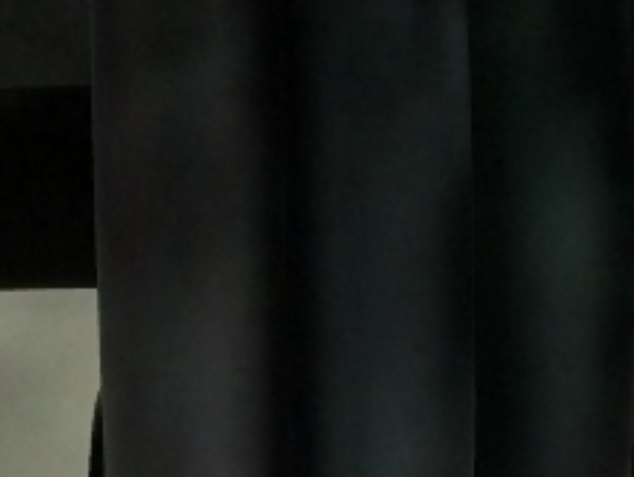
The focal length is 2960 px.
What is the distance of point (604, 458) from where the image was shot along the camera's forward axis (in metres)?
0.318

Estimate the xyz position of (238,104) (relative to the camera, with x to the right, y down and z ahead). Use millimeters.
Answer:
(-8, -13, 293)

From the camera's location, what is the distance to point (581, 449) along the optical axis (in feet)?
1.037

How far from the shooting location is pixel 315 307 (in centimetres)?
29.5

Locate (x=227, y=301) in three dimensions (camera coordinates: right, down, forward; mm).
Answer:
(-9, 6, 293)

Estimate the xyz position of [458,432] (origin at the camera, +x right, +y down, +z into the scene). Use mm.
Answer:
(14, 20, 300)

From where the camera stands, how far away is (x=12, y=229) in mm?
360

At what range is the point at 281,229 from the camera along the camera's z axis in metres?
0.298

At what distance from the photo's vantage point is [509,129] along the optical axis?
12.17 inches

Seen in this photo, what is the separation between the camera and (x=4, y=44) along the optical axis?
1439mm

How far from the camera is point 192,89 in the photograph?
0.958 feet

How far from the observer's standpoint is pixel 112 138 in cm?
29.5

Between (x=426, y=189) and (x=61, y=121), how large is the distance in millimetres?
82
